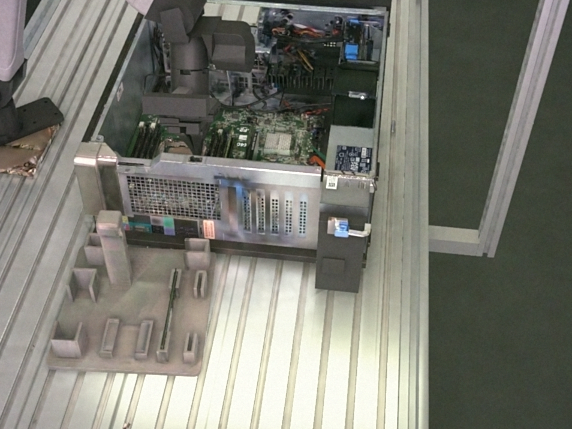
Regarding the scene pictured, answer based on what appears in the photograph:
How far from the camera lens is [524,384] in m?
2.084

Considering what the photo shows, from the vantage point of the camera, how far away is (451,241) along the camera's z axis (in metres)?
1.367

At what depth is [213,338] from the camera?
117.0 centimetres

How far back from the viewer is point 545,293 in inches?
90.25

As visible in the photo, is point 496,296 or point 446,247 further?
point 496,296

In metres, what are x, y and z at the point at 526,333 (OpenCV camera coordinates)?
(0.625, 0.311, 2.193)

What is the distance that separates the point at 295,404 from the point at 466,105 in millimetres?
1975

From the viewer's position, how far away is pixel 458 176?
8.592ft

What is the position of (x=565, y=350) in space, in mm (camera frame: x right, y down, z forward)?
(715, 347, 2159)

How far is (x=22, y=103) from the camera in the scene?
1514 mm

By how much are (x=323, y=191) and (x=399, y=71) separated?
0.557 m

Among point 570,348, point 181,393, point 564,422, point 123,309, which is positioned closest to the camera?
point 181,393

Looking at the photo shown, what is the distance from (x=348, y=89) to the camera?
4.200 feet

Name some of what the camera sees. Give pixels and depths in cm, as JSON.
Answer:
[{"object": "grey parts holder tray", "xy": [111, 286], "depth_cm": 121.9}, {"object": "green memory stick", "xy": [167, 323], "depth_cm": 114.8}]

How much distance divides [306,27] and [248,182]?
1.353 ft

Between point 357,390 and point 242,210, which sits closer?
point 357,390

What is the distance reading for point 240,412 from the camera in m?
1.090

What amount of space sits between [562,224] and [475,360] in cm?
59.1
